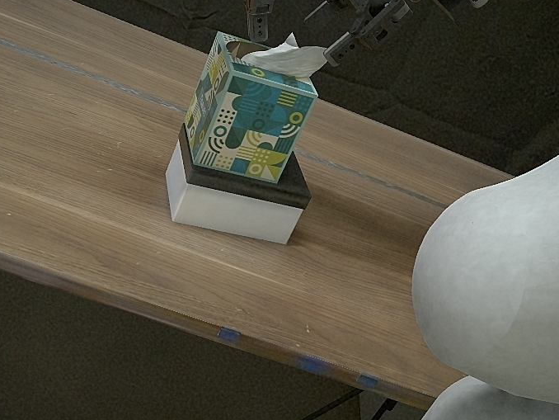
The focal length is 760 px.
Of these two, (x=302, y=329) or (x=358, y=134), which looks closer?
(x=302, y=329)

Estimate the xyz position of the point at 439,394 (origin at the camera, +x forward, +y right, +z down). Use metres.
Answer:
(0.885, 0.185, 0.214)

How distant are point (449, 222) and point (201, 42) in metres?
1.122

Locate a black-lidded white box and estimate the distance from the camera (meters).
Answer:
[291, 182], 0.980 meters

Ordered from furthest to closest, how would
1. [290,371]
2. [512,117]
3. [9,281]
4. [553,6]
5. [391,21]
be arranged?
[290,371]
[9,281]
[512,117]
[553,6]
[391,21]

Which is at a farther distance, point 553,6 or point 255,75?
point 553,6

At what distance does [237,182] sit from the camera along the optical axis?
0.934 m

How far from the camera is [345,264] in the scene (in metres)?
1.031

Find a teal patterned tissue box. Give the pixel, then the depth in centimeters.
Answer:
(228, 136), 90.3 centimeters

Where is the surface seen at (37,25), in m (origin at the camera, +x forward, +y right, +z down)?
(1.250, -0.398, -0.303)

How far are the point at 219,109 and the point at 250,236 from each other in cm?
19.1

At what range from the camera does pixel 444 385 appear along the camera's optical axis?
0.901 m

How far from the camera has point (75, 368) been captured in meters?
1.849

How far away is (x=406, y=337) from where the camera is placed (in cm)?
95.1

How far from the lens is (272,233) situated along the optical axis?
996 mm

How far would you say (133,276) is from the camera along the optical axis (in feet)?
2.753

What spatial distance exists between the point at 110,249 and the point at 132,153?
22.2 cm

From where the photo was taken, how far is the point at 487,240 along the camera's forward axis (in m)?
0.361

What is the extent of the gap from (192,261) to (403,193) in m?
0.501

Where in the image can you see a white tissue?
[294,65]
